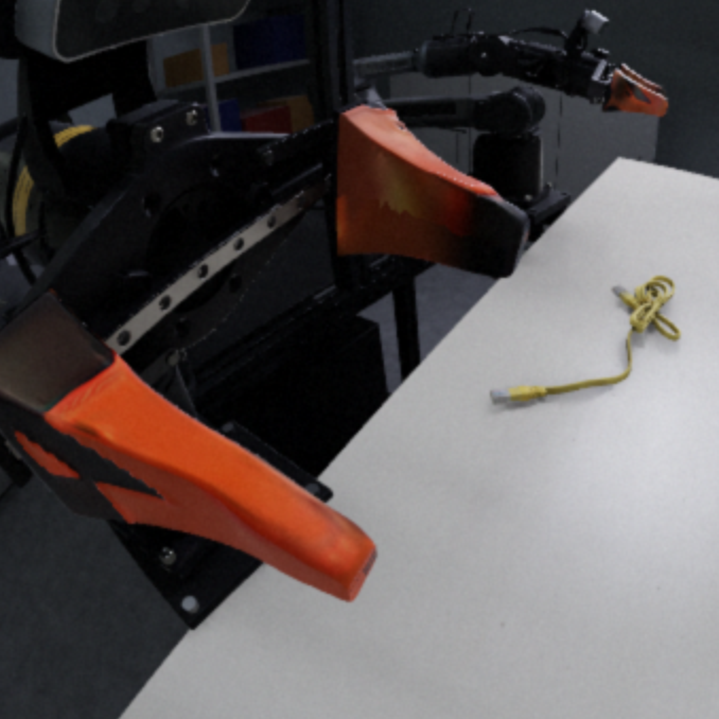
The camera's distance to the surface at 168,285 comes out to 128 mm.
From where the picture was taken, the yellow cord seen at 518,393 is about 348 mm away.
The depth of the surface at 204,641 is 240 mm.
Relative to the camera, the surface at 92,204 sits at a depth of 119 mm.
